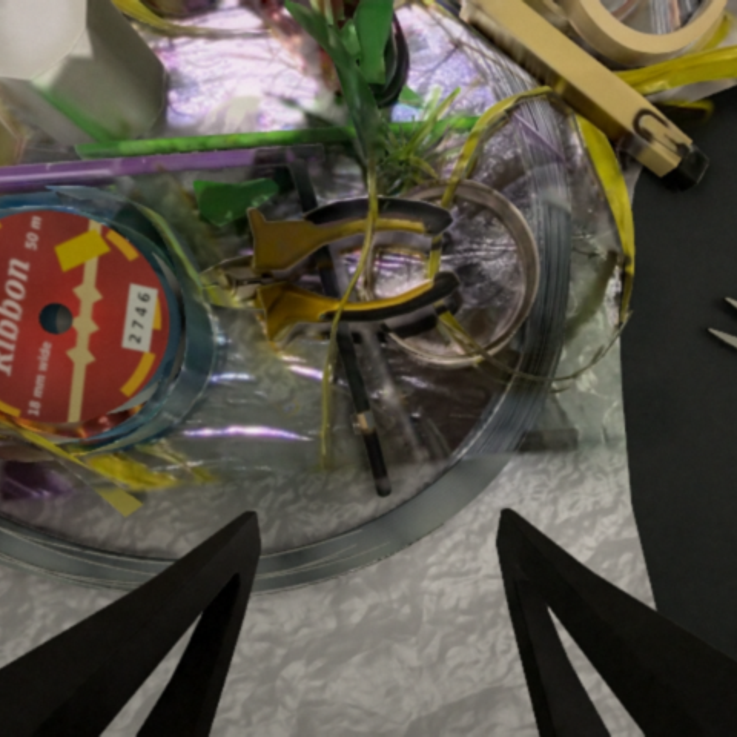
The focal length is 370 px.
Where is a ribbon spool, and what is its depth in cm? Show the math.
Position in the image: (74, 284)
Endpoints: (59, 211), (59, 423)
Apparent size = 423 − 211 = 212 px
Actual size ≈ 7.9 cm
Distance from the camera = focal length × actual size / apparent size = 370 × 7.9 / 212 = 13.8 cm
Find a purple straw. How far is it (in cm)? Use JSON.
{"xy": [177, 163], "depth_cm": 16.3}
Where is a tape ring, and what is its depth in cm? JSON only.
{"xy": [426, 191], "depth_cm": 17.1}
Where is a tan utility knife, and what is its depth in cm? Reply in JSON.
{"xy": [576, 79], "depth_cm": 16.9}
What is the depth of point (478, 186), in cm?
16.9
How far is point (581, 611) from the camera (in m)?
0.064
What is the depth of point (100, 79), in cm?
13.9
